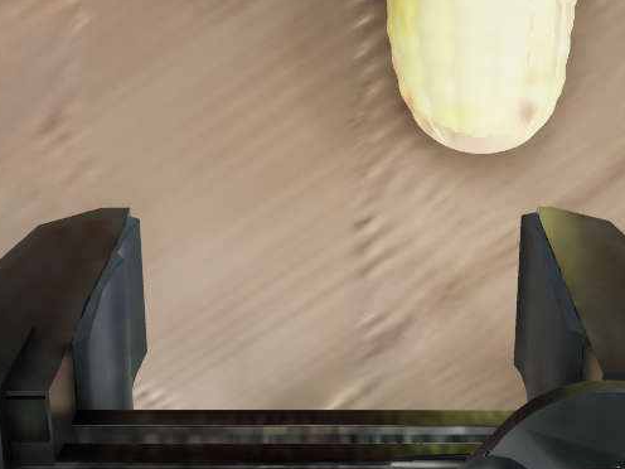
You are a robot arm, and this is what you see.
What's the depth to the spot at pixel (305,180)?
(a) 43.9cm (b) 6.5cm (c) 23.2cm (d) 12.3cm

c

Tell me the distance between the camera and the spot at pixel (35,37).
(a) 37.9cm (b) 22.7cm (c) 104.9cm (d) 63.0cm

b

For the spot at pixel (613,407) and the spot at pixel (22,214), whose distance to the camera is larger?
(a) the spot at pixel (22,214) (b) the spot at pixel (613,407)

a

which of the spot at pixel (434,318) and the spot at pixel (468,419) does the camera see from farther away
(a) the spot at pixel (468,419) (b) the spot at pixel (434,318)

b

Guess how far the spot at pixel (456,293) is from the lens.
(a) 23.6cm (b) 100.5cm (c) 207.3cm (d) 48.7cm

a

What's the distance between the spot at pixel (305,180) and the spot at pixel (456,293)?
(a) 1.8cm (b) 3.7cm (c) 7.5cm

b

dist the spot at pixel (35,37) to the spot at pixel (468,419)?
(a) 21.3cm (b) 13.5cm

b

